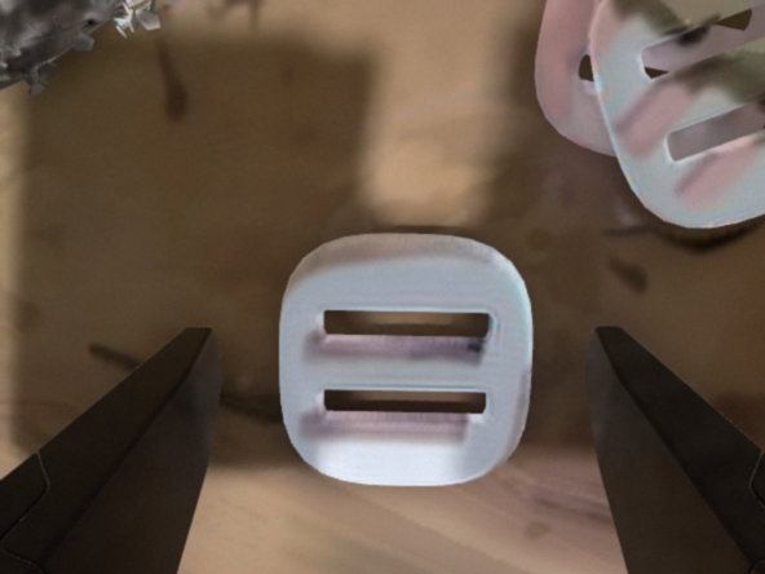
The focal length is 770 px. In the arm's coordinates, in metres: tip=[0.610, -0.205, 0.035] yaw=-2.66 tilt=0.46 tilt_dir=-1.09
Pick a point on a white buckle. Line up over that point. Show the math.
White buckle: at (657, 180)
Spot straight below the gripper: (404, 340)
Error right in the image ≈ 0.040 m
Error up in the image ≈ 0.027 m
Image right, in the arm's axes = (cos(yaw), sin(yaw)) = (cos(-2.66), sin(-2.66)) = (-0.886, -0.463)
Image up, in the arm's axes = (-sin(yaw), cos(yaw)) = (0.463, -0.886)
Move = error right × image right + error up × image up = 0.040 × (-0.886, -0.463) + 0.027 × (0.463, -0.886) = (-0.023, -0.042) m
New position = tip + move = (0.610, -0.205) + (-0.023, -0.042) = (0.587, -0.247) m
Length of the move = √((-0.023)² + (-0.042)²) = 0.048 m
Lined up already (within 0.02 m)? 0.048 ≥ 0.02, so no
